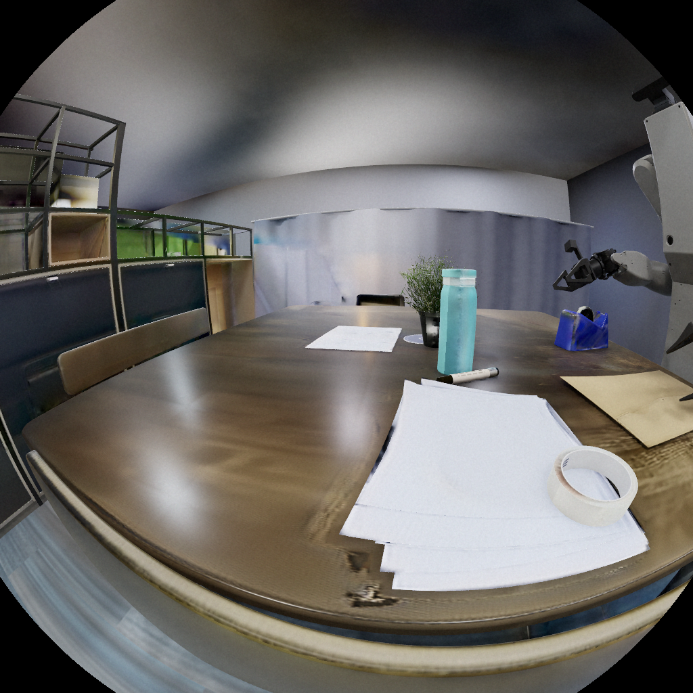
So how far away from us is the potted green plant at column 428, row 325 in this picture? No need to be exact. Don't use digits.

sixty-eight centimetres

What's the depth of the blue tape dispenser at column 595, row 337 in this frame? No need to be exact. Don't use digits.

sixty-one centimetres

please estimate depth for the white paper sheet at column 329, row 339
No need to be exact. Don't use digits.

eighty-one centimetres

